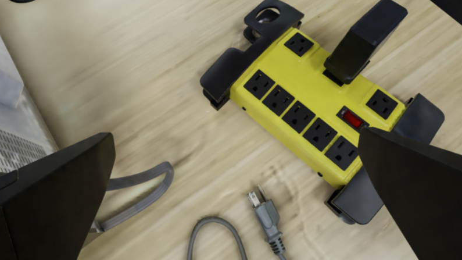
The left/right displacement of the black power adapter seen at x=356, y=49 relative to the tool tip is 13.3 centimetres right.
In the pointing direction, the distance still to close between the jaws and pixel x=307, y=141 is 19.7 centimetres.
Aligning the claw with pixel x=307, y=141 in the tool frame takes 9.3 centimetres right and 10.5 centimetres down.
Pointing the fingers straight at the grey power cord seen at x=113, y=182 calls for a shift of 9.1 centimetres left and 10.1 centimetres down.
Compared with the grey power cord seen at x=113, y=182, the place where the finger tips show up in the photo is higher.
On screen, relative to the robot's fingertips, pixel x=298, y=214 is lower.
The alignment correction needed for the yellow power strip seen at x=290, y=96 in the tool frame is 7.9 centimetres right and 6.4 centimetres down.
